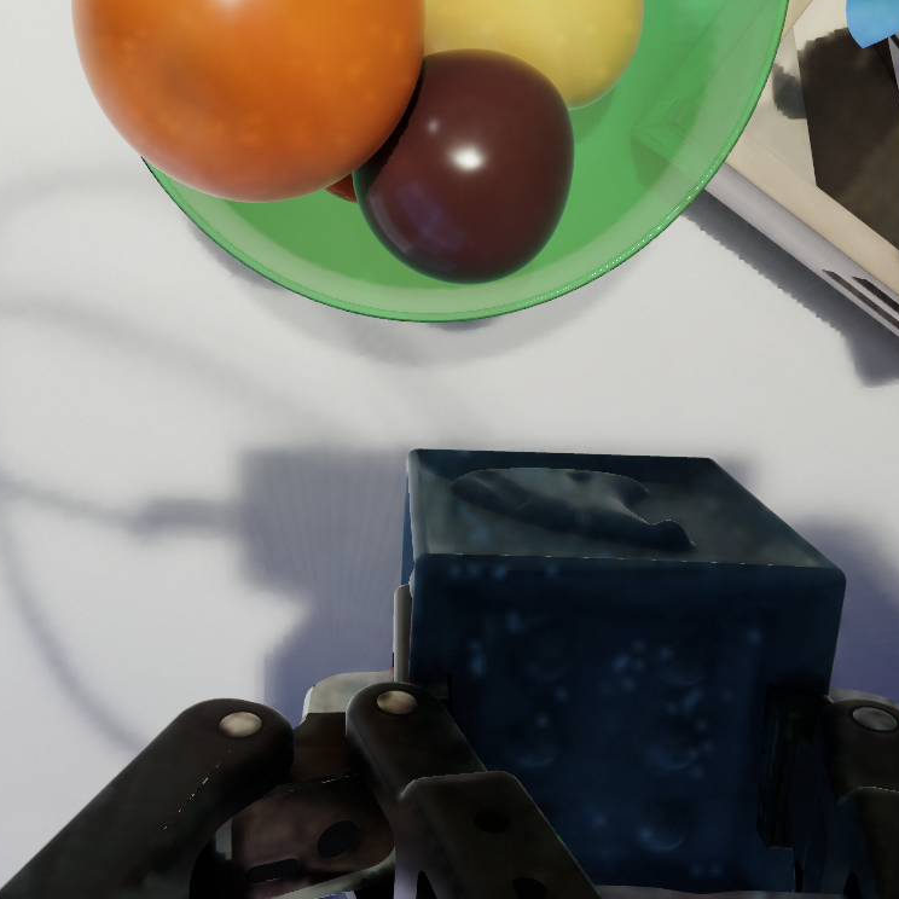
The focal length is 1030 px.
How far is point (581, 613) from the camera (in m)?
0.134
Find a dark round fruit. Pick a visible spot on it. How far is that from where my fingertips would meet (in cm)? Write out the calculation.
Where the fingertips would meet: pixel (564, 643), depth ≈ 17.1 cm
Dark round fruit: pixel (500, 206), depth ≈ 22.4 cm
Ahead = object depth - fingertip depth = 22.4 - 17.1 = 5.3 cm
Right of the fingertips ≈ -0.4 cm
Down from the fingertips ≈ -8.5 cm
Distance = sqrt(ahead^2 + right^2 + down^2) = sqrt(5.3^2 + (-0.4)^2 + (-8.5)^2) = 10.0 cm
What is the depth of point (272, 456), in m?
0.334
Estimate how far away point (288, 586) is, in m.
0.346
